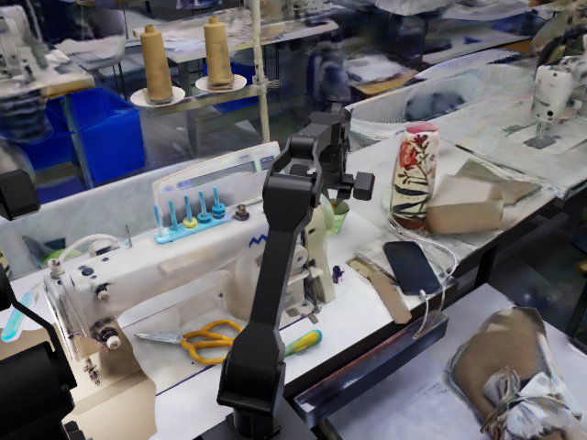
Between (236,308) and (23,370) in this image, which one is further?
(236,308)

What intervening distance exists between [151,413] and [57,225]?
0.751 meters

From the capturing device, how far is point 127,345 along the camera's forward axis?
0.930 meters

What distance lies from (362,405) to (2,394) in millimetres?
902

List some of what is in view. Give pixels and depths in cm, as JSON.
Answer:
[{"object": "beige block", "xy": [454, 209], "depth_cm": 116.7}, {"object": "thread stand", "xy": [160, 107], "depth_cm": 106.7}, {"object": "brown strip", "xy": [386, 297], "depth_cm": 102.6}, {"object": "blue bobbin stand", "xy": [166, 234], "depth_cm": 83.8}, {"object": "tall floral container", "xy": [413, 186], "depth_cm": 113.8}]

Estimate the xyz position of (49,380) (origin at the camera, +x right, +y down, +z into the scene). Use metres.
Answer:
(-0.190, 0.126, 0.406)

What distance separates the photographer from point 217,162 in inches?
35.35

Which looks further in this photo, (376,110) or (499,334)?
(376,110)

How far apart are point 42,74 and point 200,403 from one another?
1841 mm

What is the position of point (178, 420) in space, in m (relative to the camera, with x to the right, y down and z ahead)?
(-0.178, 0.311, 0.807)

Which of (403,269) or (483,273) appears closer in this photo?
(403,269)

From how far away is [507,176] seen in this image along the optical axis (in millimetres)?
1400

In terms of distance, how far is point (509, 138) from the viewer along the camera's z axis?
5.294 feet

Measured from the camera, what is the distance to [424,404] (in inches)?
45.68

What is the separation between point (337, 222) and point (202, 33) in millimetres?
1762

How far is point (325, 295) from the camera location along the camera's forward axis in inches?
39.53

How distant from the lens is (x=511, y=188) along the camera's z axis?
1352 mm

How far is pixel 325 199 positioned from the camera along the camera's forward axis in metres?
0.971
